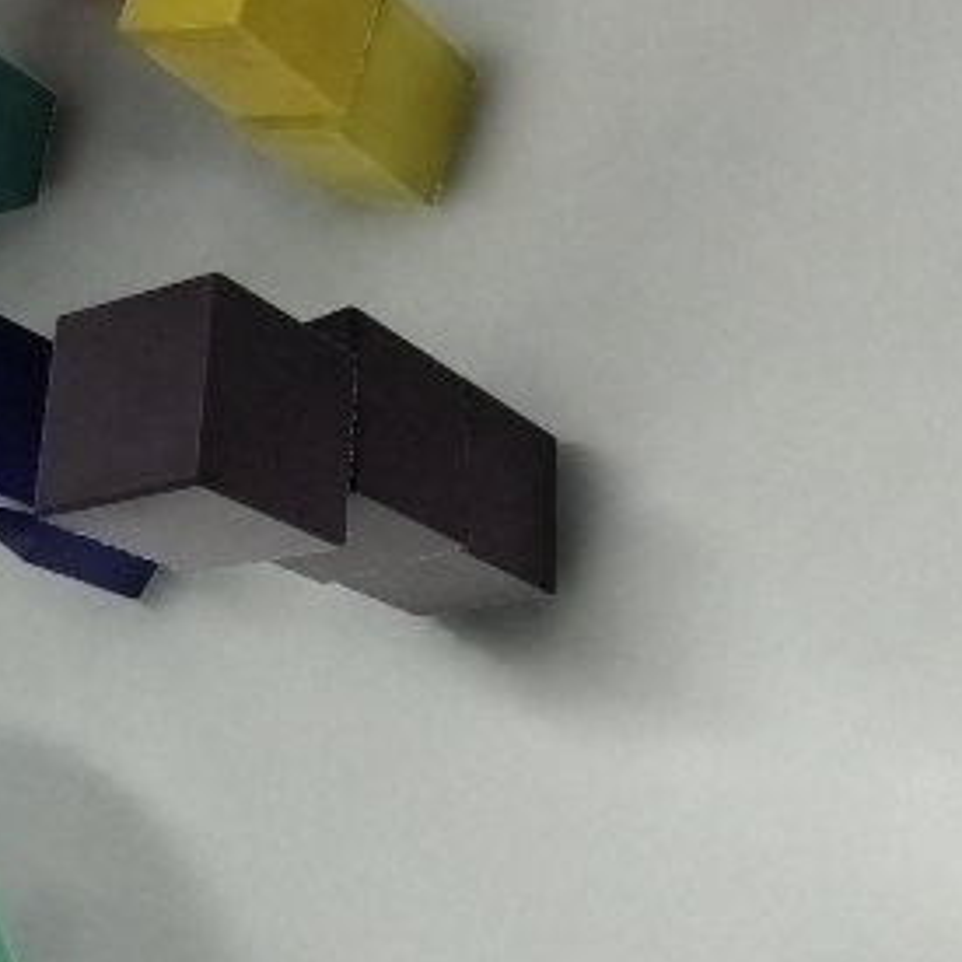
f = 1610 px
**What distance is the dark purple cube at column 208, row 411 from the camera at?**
About 174 mm.

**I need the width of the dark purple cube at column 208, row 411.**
About 35 mm.

